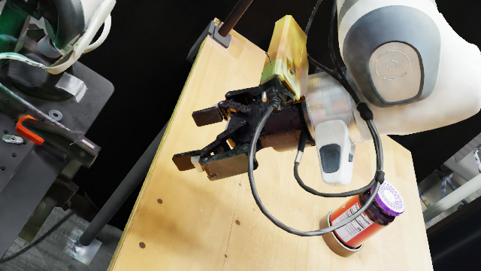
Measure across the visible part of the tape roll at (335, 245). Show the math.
Real size ≈ 6.2 cm
Opposite edges: (323, 239), (357, 251)
Size in the image = √((357 − 323)² + (251 − 239)²) = 36 px
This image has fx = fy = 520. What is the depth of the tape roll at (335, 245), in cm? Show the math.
Depth = focal length × real size ÷ size in the image = 520 × 6.2 ÷ 36 = 89.6 cm
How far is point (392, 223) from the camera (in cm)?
103.8
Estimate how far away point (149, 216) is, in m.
0.693
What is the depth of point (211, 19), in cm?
117.9
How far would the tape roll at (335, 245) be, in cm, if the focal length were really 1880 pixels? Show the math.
Depth = focal length × real size ÷ size in the image = 1880 × 6.2 ÷ 36 = 323.8 cm
